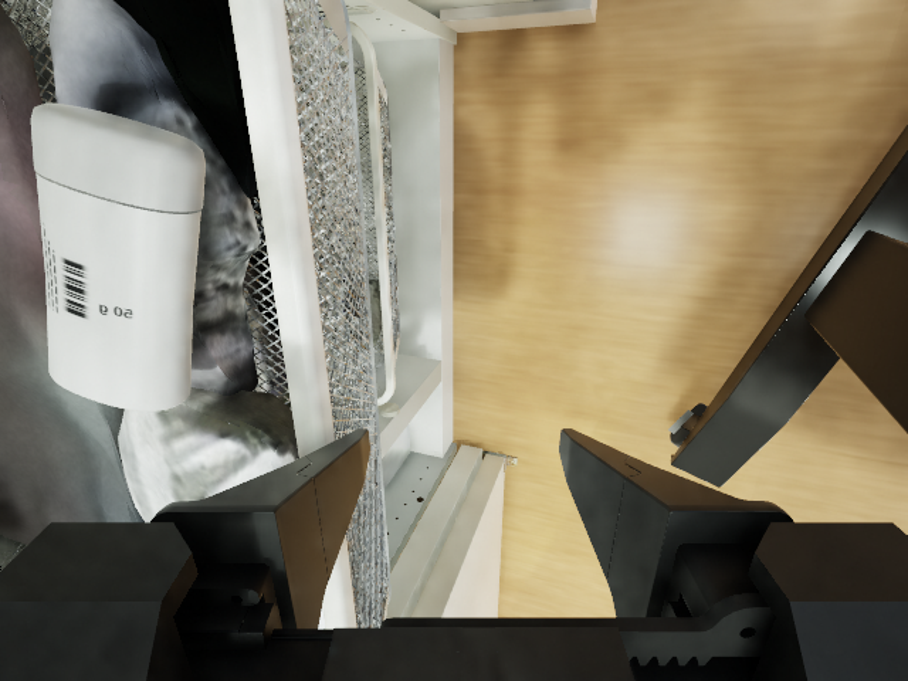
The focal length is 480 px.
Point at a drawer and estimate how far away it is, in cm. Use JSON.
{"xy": [264, 57], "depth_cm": 11.0}
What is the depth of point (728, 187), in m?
0.62
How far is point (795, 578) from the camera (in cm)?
8.8
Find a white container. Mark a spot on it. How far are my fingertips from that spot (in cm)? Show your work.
Where the fingertips would meet: pixel (464, 436), depth: about 17.9 cm
White container: pixel (128, 220), depth: about 16.5 cm
Forward = object depth - fingertip depth = 16.5 - 17.9 = -1.4 cm
Right of the fingertips: about -11.6 cm
Down from the fingertips: about -7.7 cm
Distance = sqrt(forward^2 + right^2 + down^2) = sqrt((-1.4)^2 + (-11.6)^2 + (-7.7)^2) = 14.0 cm
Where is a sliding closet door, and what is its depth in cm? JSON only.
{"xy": [464, 580], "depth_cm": 68.9}
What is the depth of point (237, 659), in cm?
10.0
